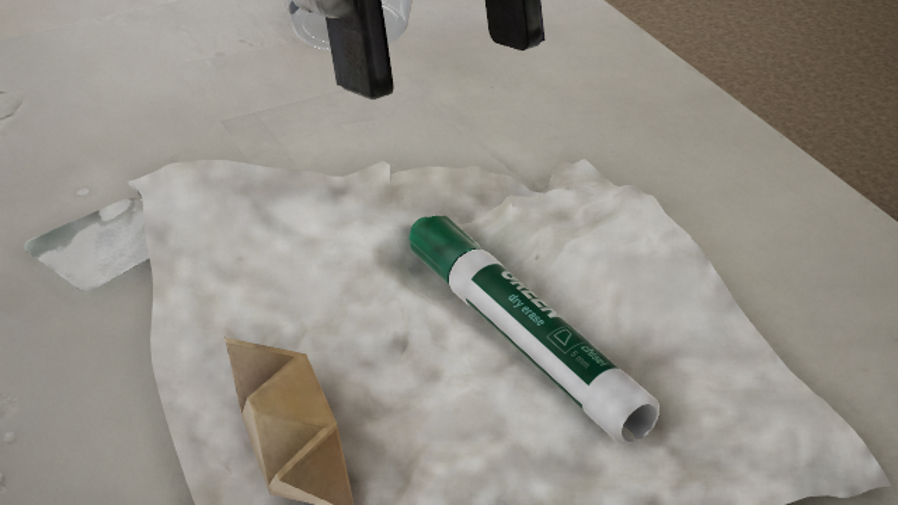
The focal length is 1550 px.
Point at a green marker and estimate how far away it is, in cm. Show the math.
Pixel: (510, 312)
Edges: (535, 366), (571, 326)
Span in the image = √((571 - 535)² + (366 - 326)²) = 54 px
True span ≈ 1.7 cm
Depth = focal length × true span / span in the image = 1550 × 1.7 / 54 = 48.8 cm
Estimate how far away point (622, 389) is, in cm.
46.7
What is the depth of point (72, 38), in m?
0.68
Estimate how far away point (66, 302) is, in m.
0.53
